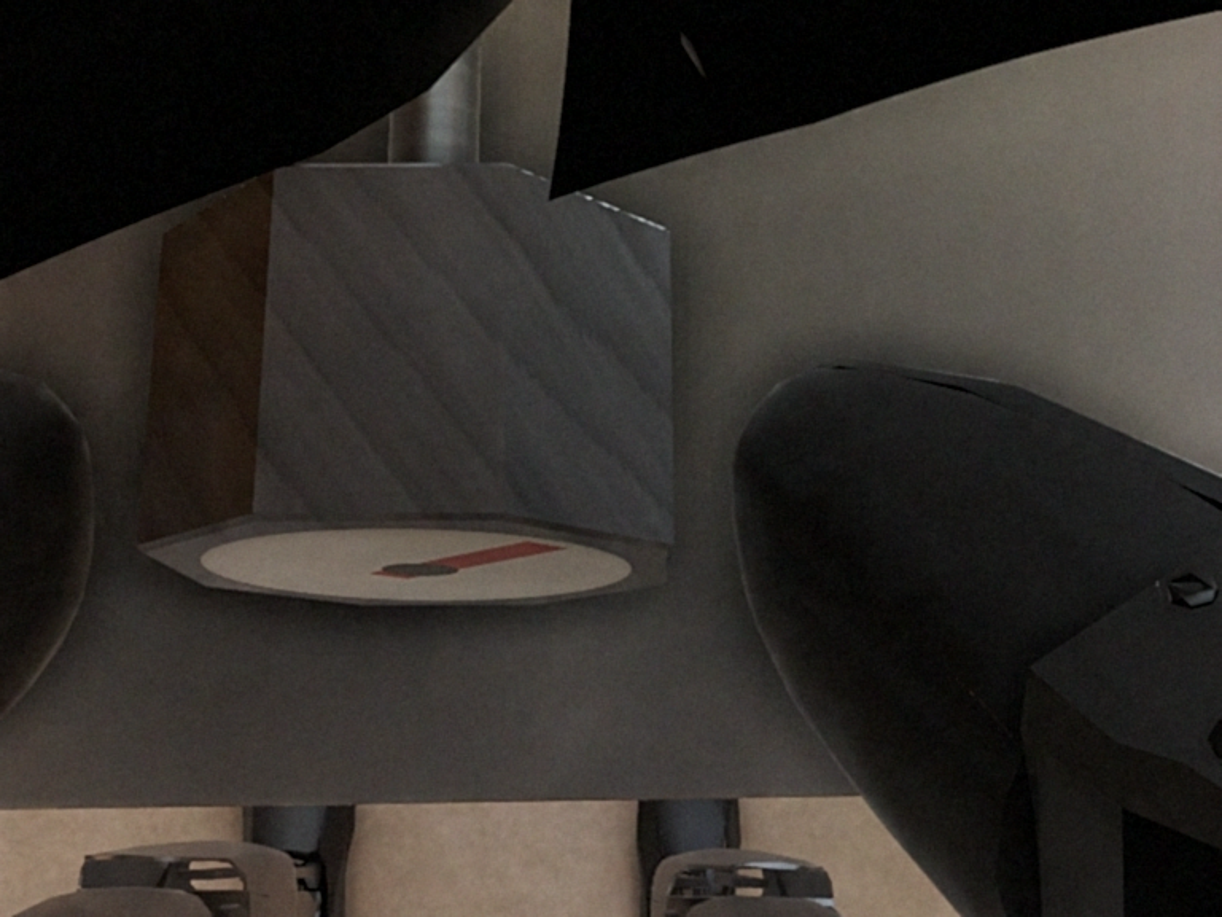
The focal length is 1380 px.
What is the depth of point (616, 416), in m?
0.066
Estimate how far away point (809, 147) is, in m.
0.089
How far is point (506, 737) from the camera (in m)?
0.090
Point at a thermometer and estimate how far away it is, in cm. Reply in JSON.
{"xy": [474, 430], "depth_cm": 6.0}
